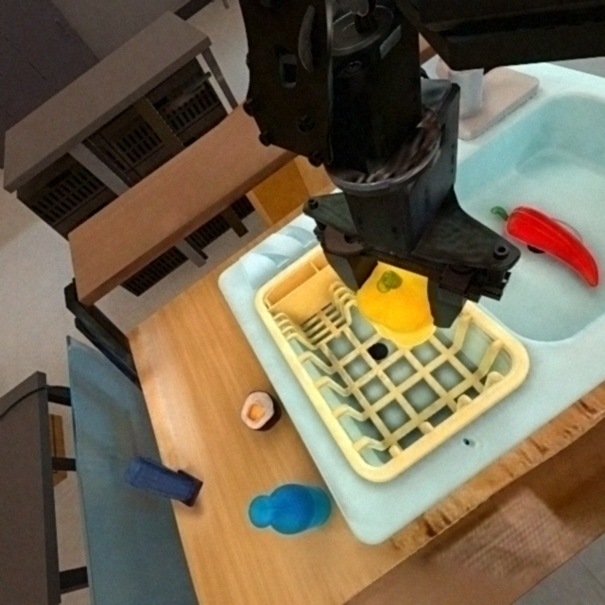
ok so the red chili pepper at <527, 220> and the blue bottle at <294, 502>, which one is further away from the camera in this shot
The red chili pepper.
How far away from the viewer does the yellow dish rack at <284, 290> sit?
309 mm.
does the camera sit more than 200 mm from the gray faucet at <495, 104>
Yes.
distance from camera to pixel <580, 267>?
271 mm.
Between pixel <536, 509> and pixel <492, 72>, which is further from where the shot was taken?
Pixel <492, 72>.
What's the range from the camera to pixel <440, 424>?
208 mm.
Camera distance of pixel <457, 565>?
252 mm.
